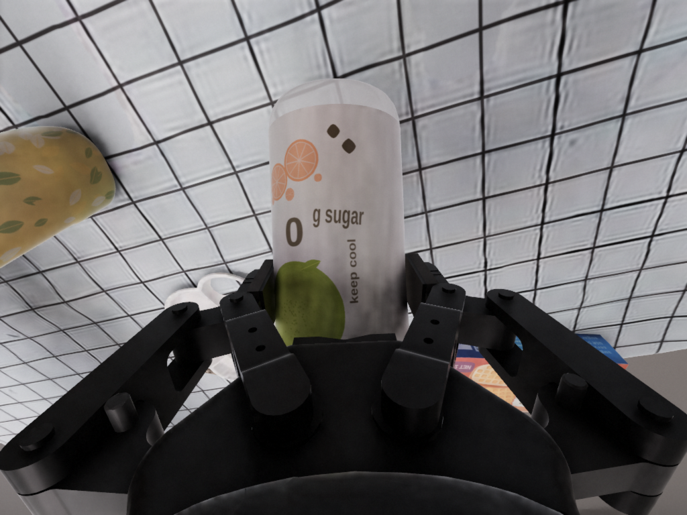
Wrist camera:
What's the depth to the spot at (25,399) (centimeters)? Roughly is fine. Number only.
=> 44
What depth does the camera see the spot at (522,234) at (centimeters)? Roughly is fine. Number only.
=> 26
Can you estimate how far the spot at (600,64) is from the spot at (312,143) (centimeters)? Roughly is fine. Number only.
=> 21
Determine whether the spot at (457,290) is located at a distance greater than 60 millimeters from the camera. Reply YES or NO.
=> YES
